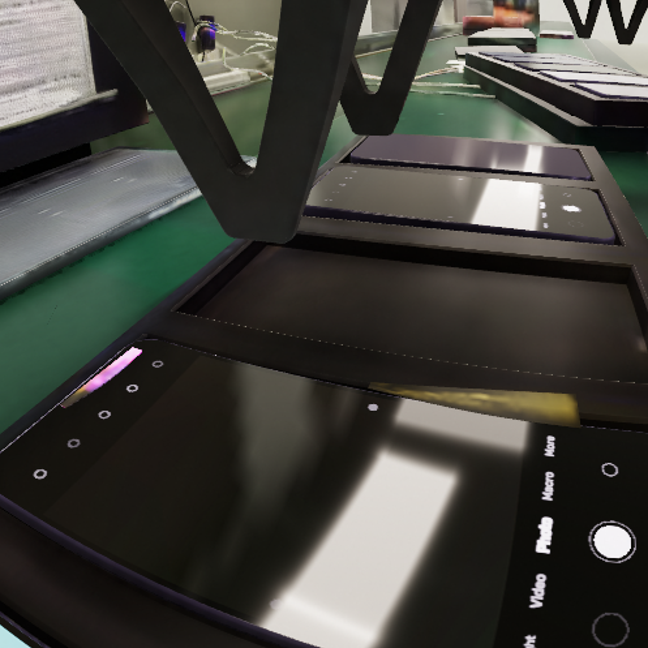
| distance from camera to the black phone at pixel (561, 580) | 3.8 inches. |
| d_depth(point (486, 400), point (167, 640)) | 2.2 inches. |
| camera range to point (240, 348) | 6.7 inches. |
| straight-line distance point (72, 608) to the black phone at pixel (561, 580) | 3.8 inches. |
